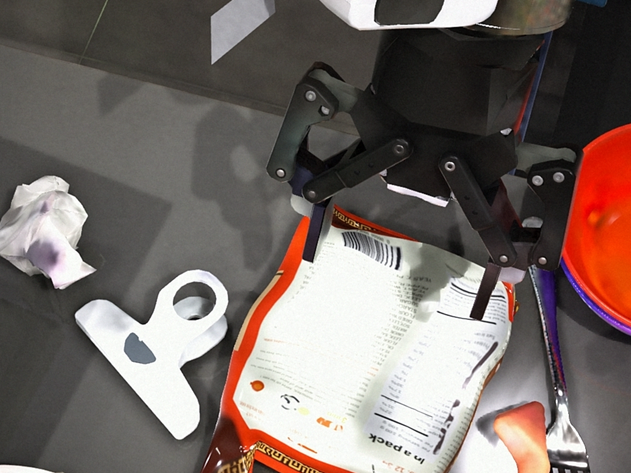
1. How distant is the white crumpled paper at pixel (38,211) from the orange plush toy at pixel (528,431)? Reply in plain English.
The distance from the orange plush toy at pixel (528,431) to the white crumpled paper at pixel (38,211) is 307mm.
2. Say whether the white crumpled paper at pixel (38,211) is located less than 1000mm from the camera that shot this. Reply YES or NO.
YES
3. Estimate the camera's range to the fork at pixel (561,451). Reply in plain English.
The distance between the lens and the fork at pixel (561,451) is 756mm.
4. Tell me how much more distant the bag clip at pixel (143,369) is than pixel (489,171). Reply in plain English.
Compared with pixel (489,171), the bag clip at pixel (143,369) is farther from the lens by 138mm.
5. Pick the farther one: pixel (127,6) or the orange plush toy at pixel (528,431). Reply in plain English.
Of the two, pixel (127,6) and the orange plush toy at pixel (528,431), the farther is pixel (127,6).
